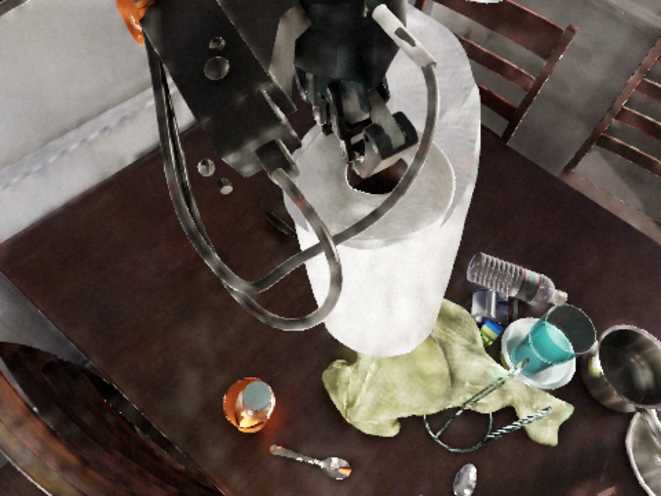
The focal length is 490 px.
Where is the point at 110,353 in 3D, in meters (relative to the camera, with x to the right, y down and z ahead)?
(-0.372, 0.179, 0.851)

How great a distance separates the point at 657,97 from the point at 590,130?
307mm

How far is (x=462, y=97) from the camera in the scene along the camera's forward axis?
0.423m

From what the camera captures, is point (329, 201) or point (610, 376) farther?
point (610, 376)

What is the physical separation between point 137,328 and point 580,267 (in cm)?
90.8

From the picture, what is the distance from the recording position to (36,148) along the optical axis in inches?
34.65

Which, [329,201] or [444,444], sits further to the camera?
[444,444]

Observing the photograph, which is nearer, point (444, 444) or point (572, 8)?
point (444, 444)

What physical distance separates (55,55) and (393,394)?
771 millimetres

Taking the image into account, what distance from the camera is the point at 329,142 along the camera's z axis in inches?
14.72

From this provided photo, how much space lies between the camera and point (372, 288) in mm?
387

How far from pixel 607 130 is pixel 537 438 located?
120.6 cm

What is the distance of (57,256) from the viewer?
93.4 cm

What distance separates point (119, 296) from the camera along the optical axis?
905 millimetres

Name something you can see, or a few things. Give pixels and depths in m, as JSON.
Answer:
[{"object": "teal cup", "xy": [558, 325], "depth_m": 0.843}, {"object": "spoon", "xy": [463, 489], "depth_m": 0.785}, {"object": "clear plastic bottle", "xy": [504, 274], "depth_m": 0.937}, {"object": "steel saucepan", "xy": [614, 369], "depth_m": 0.917}]

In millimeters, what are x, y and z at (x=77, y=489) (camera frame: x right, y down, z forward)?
(-298, 286, 594)

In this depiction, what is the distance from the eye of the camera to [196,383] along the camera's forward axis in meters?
0.837

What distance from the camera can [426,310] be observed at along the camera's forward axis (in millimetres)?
478
